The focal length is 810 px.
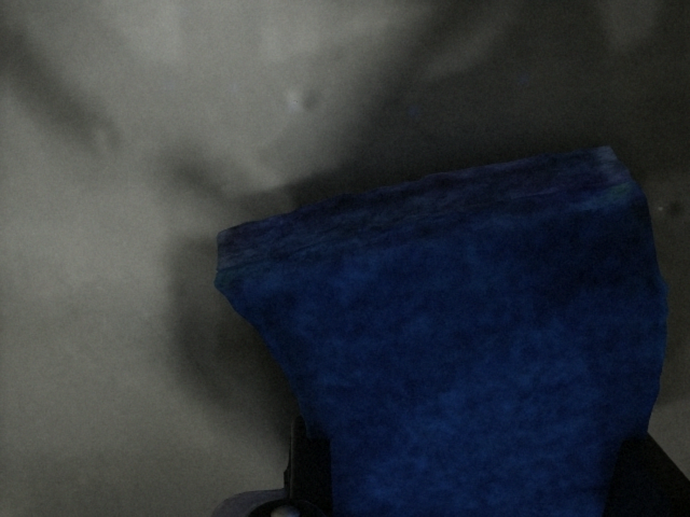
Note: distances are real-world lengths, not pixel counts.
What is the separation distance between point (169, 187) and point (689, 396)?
122 millimetres

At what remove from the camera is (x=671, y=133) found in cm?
15.4

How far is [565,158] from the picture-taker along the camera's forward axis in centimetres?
13.6

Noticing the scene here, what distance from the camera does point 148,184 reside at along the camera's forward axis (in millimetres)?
153

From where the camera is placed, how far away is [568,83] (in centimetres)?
14.9

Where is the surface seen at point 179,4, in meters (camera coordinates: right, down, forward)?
(-0.028, -0.043, 0.139)

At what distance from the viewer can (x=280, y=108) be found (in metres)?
0.148

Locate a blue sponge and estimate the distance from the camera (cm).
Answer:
(523,377), 14.0 cm

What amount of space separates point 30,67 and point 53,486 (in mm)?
96

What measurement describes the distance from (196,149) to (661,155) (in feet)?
0.290

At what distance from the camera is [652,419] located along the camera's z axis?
0.185m

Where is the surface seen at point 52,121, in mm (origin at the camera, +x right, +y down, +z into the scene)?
(-53, -25, 146)

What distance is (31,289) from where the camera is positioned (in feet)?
0.530

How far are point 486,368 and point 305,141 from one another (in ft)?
0.174

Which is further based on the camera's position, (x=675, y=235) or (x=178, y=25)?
(x=675, y=235)

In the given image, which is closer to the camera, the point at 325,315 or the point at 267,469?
the point at 325,315

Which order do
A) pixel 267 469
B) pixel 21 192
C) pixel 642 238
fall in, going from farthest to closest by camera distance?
pixel 267 469 → pixel 21 192 → pixel 642 238

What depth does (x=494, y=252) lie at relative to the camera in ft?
0.421
